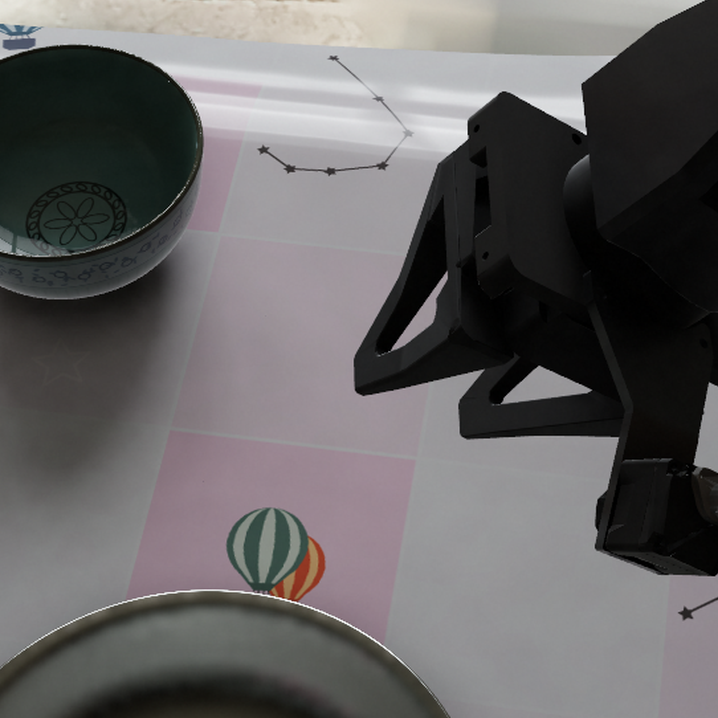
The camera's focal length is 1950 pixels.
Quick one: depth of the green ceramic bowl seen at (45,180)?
80.4 centimetres
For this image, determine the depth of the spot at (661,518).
49.0 centimetres
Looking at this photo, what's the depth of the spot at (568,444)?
73.3 centimetres
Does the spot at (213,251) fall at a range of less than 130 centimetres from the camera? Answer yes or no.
yes
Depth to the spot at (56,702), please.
66.0 centimetres
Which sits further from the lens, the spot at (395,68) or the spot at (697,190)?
the spot at (395,68)
